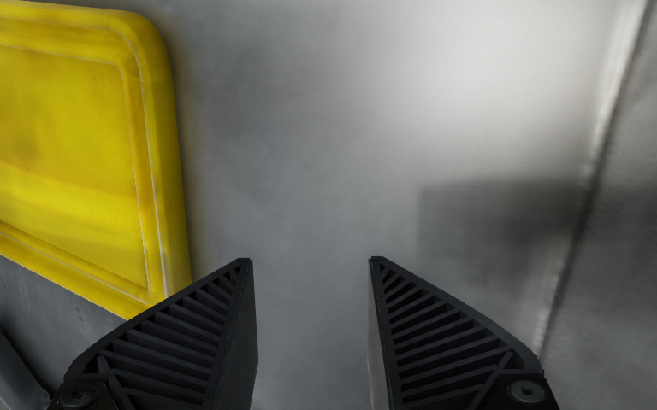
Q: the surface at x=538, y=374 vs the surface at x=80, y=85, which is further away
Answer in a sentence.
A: In terms of distance to the camera, between the surface at x=538, y=374 and the surface at x=80, y=85 the larger belongs to the surface at x=80, y=85.
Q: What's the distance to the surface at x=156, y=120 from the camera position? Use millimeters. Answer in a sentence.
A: Looking through the camera, the surface at x=156, y=120 is about 207 millimeters away.
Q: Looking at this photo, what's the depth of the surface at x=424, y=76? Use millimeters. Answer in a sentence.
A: The camera is separated from the surface at x=424, y=76 by 153 millimeters.
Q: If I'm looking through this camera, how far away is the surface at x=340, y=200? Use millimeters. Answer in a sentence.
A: Seen from the camera, the surface at x=340, y=200 lies at a depth of 181 millimeters.
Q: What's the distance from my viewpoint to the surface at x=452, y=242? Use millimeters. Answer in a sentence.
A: Measured from the camera, the surface at x=452, y=242 is 163 millimeters away.
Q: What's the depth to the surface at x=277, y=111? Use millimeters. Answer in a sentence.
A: From the lens, the surface at x=277, y=111 is about 185 millimeters away.
